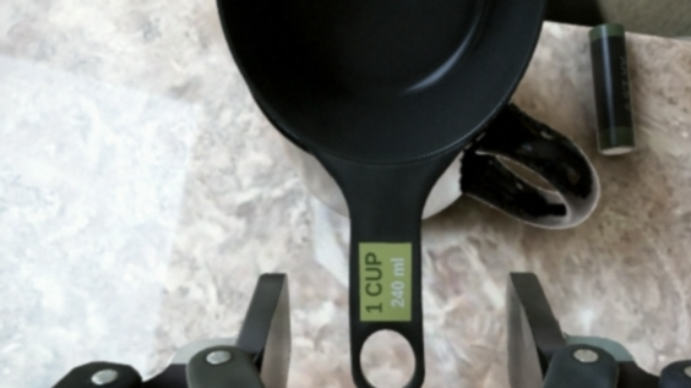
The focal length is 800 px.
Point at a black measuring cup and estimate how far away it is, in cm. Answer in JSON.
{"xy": [406, 88], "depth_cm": 23.9}
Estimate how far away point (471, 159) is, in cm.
24.6
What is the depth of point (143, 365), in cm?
30.7
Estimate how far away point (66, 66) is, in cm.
32.3
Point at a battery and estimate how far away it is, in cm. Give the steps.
Position in the image: (609, 37)
Opposite edges: (605, 23), (617, 154)
Span in the image = sqrt((617 - 605)**2 + (154 - 23)**2) = 132 px
True span ~ 5.1 cm
Distance = focal length * true span / span in the image = 800 * 5.1 / 132 = 30.9 cm
